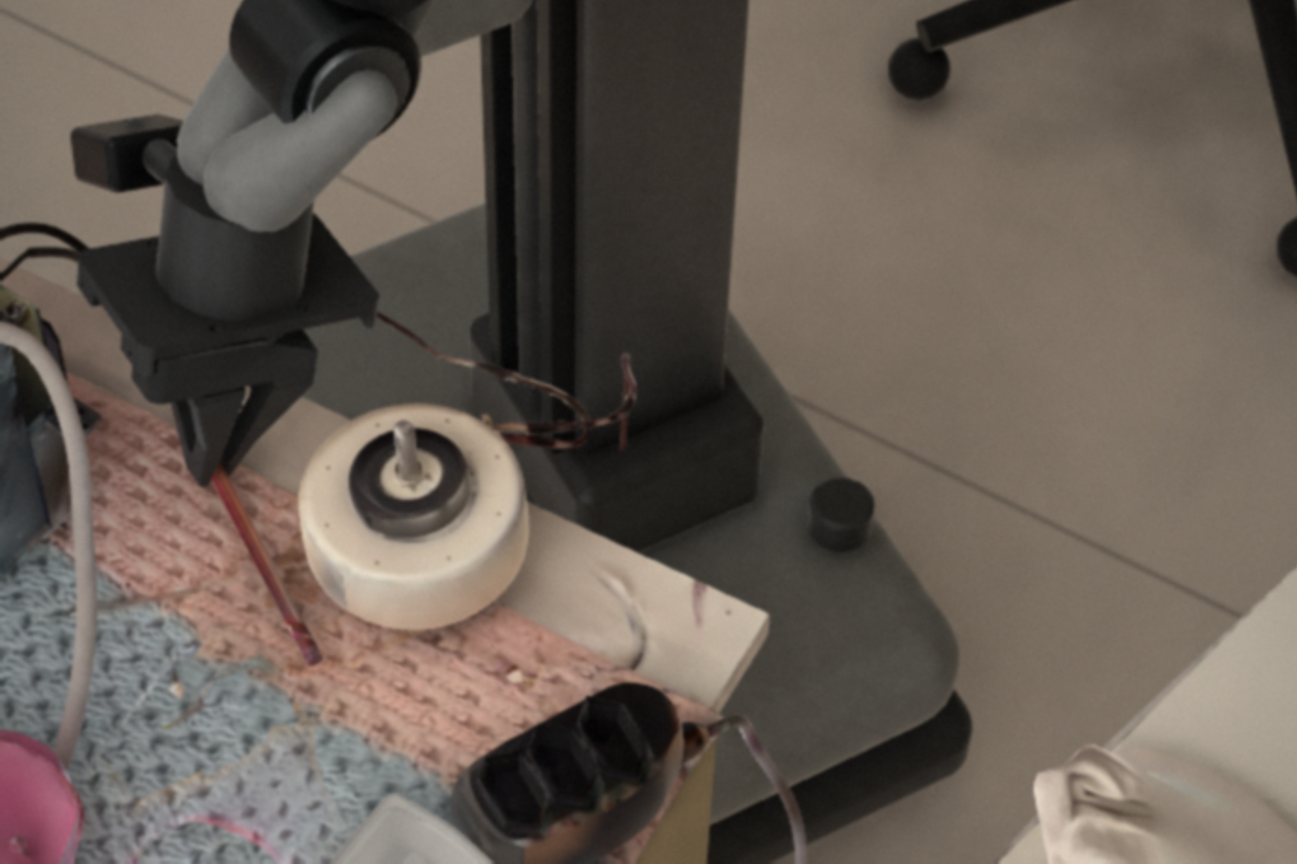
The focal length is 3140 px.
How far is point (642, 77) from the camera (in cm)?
163.3
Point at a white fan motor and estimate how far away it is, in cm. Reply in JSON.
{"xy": [366, 495], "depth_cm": 122.5}
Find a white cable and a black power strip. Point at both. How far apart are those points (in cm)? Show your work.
White cable: pixel (83, 469), depth: about 115.4 cm
Black power strip: pixel (614, 739), depth: about 120.2 cm
Difference across the image: about 22.0 cm
Depth difference = 120.2 - 115.4 = 4.8 cm
Distance = sqrt(difference across the image^2 + depth difference^2) = sqrt(22.0^2 + 4.8^2) = 22.5 cm
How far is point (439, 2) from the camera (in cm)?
145.3
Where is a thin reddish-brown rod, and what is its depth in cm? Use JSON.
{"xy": [280, 594], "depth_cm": 123.8}
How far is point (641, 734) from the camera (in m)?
1.188
